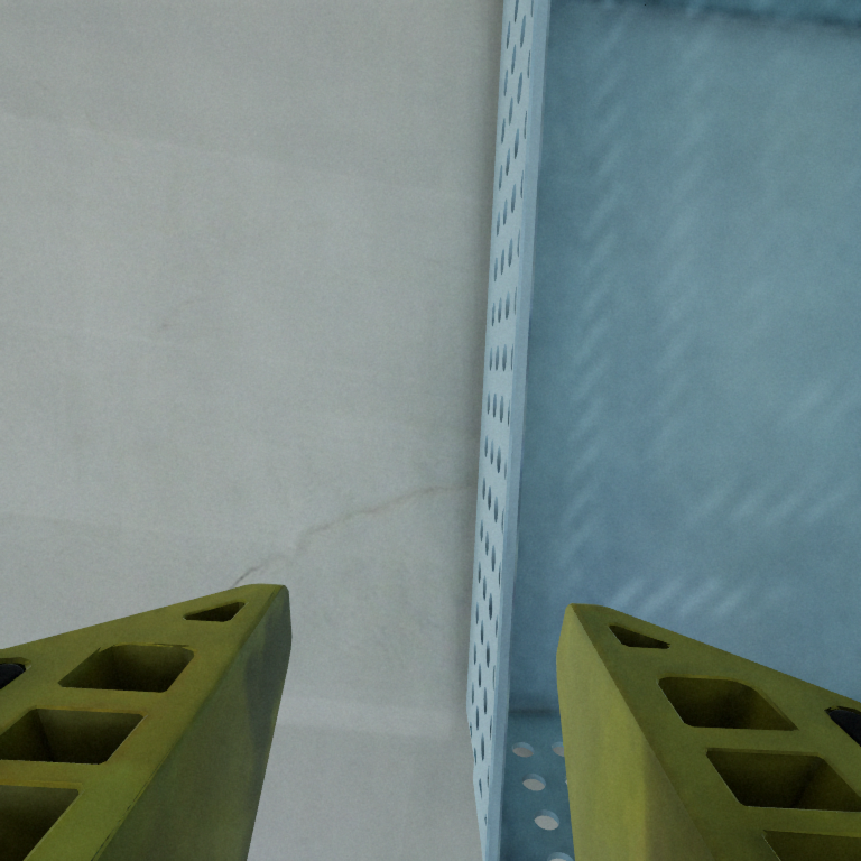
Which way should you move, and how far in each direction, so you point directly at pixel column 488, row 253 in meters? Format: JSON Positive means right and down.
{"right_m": 0.018, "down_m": -0.014}

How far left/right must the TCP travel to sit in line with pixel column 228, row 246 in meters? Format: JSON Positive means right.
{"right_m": -0.075}

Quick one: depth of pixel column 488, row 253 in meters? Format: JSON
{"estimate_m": 0.238}

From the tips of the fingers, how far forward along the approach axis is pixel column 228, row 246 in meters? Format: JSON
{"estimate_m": 0.156}

